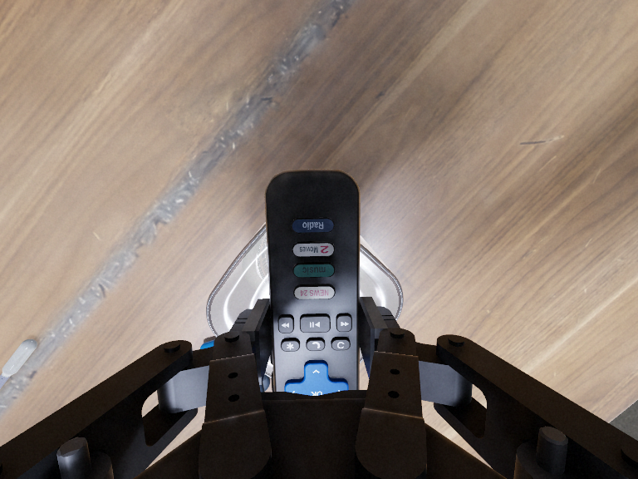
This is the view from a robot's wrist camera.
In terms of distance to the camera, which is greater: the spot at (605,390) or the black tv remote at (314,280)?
The spot at (605,390) is further away.
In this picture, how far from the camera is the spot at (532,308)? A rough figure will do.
That's 0.30m.
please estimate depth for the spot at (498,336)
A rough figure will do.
It's roughly 0.31m from the lens.
